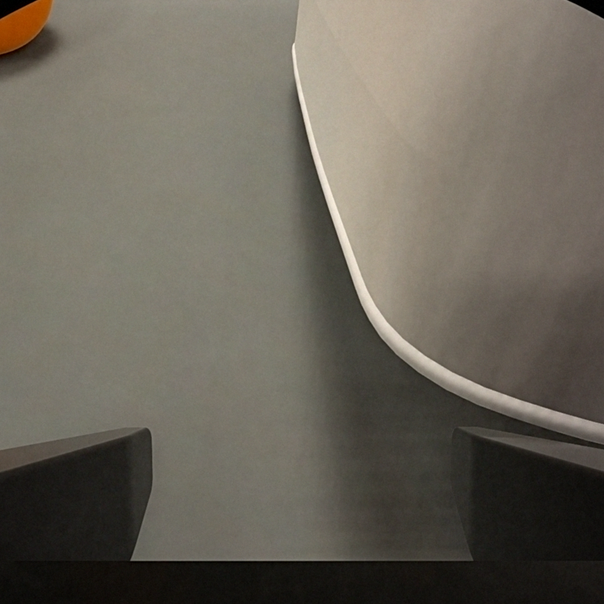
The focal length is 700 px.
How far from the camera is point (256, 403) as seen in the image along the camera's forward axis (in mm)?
178

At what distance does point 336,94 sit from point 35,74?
20.5 cm

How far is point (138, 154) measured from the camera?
265 mm

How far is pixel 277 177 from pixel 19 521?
198 mm

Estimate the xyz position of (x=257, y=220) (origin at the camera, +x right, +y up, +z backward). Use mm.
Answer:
(-15, 28, -236)

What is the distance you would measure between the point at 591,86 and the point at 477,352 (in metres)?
0.037

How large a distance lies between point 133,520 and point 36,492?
3.1 cm

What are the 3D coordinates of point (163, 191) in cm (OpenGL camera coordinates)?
(-4.9, 3.9, -24.7)

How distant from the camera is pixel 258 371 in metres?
0.186

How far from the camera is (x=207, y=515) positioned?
155 mm

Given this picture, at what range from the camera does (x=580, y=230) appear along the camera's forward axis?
0.084 meters

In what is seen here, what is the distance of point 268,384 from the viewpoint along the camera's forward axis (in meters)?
0.183

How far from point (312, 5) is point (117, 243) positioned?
9.9cm

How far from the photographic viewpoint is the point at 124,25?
0.356m

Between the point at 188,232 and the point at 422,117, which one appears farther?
the point at 188,232

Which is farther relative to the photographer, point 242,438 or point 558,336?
point 242,438

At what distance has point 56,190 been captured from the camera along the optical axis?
24.6cm

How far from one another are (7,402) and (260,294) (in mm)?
75

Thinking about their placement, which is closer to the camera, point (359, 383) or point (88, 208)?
point (359, 383)

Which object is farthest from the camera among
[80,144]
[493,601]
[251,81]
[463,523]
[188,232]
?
[251,81]

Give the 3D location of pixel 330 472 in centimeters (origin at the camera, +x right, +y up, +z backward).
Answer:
(0.7, -4.0, -16.4)

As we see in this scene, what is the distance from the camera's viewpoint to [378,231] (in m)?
0.116

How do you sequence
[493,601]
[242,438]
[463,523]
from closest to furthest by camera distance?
[493,601]
[463,523]
[242,438]
